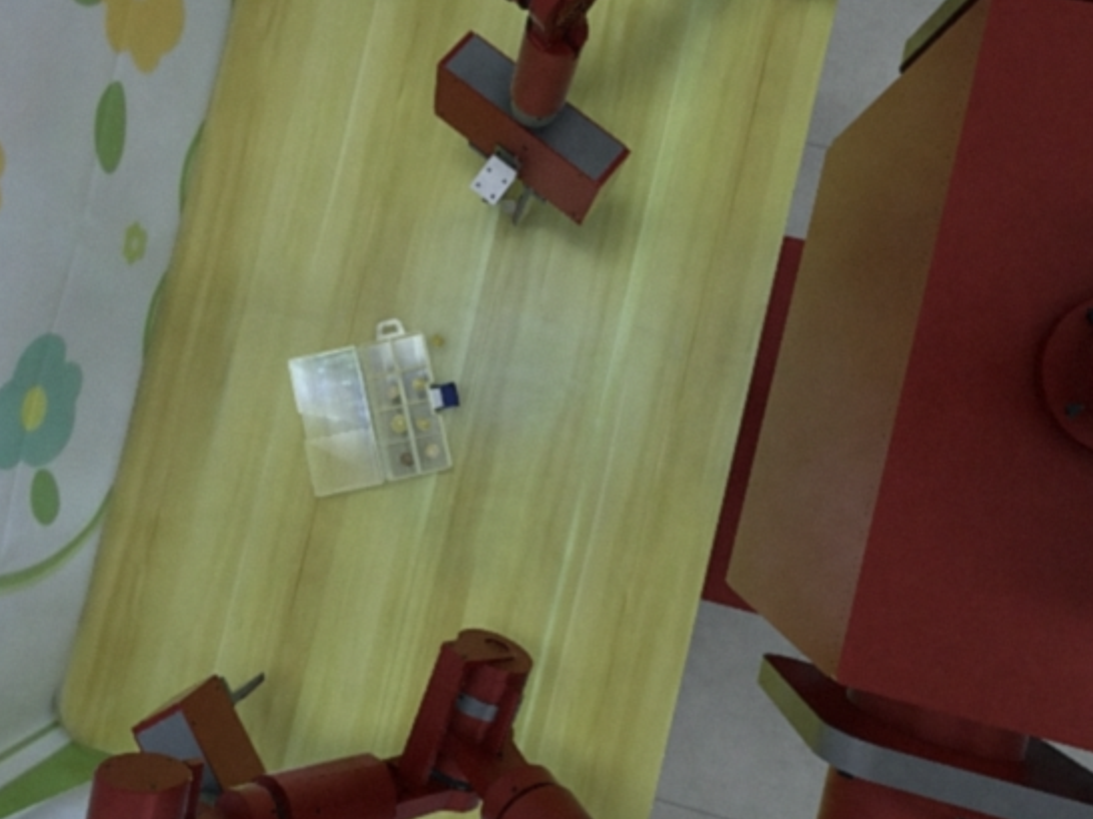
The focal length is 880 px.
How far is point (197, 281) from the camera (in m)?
0.92
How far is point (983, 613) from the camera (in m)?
0.36
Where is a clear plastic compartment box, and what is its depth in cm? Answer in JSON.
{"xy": [349, 449], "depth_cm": 86.7}
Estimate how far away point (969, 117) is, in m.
0.37
